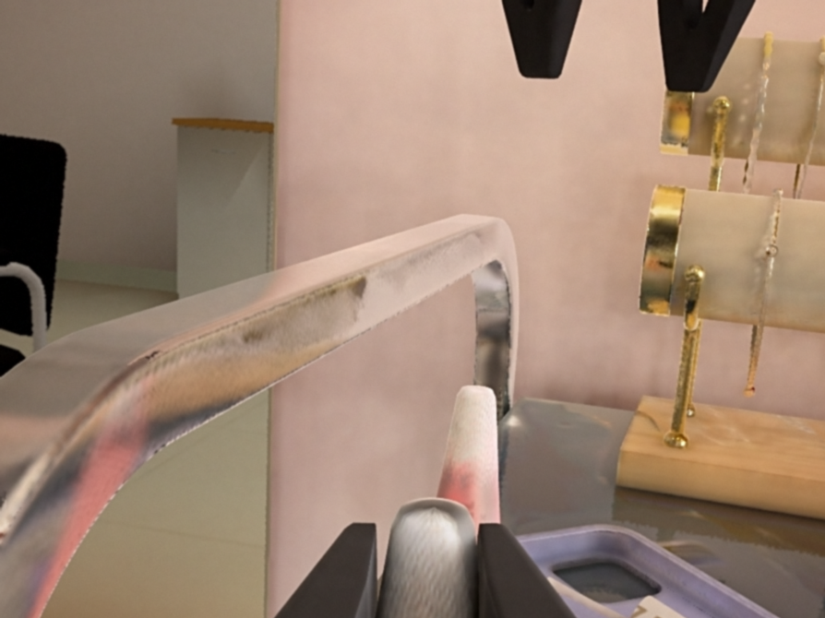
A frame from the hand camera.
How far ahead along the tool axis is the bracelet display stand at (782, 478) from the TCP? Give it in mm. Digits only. 244
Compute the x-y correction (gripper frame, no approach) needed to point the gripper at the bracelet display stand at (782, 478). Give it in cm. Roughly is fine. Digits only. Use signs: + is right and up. [+14, -17]
